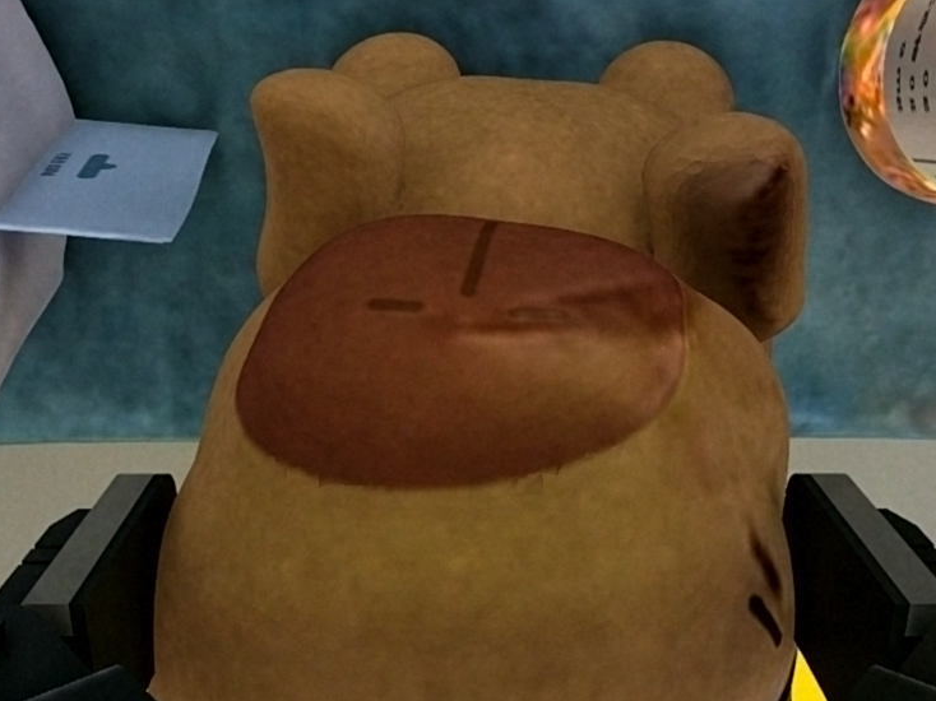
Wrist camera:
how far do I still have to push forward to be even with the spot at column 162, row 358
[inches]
5.6 inches.
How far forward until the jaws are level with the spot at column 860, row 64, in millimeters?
119 millimeters.
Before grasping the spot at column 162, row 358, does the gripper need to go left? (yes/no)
Yes.
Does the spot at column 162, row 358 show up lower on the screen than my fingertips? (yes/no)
No.
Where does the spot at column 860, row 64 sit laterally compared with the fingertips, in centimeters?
9.1 centimeters right.
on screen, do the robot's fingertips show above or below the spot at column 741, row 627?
Above.
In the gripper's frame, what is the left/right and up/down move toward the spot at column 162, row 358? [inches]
3.4 inches left / 0.8 inches down.
